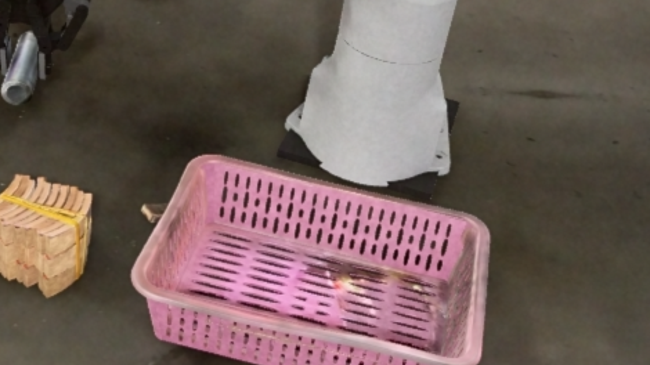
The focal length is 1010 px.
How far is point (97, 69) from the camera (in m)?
1.16
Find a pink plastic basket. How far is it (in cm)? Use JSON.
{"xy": [206, 185], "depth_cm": 94.9}
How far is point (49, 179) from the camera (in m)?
0.98
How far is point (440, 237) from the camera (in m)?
0.94
